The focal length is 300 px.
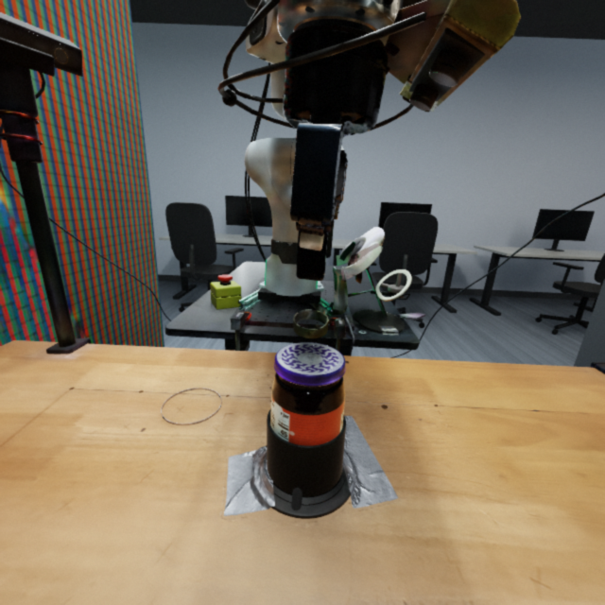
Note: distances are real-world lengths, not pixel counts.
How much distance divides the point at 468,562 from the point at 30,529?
0.37m

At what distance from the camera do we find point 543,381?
517 mm

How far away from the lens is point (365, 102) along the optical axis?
208 mm

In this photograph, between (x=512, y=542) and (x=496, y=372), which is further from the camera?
(x=496, y=372)

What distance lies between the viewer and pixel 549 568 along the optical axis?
243mm

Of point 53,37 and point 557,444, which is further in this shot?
point 53,37

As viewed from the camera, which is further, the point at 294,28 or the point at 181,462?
the point at 181,462

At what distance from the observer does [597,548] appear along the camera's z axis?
0.850ft

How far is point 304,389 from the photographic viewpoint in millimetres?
258

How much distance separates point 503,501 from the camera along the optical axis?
0.978ft

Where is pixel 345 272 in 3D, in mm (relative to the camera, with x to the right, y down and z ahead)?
(99, -68, 690)

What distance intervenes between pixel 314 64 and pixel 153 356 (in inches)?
20.09

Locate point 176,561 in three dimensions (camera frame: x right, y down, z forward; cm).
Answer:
(-9.9, 20.4, 23.7)

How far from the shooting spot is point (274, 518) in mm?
272

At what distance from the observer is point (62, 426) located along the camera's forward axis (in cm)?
37.0

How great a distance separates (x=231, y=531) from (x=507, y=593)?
8.63 inches

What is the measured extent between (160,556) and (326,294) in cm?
79.7
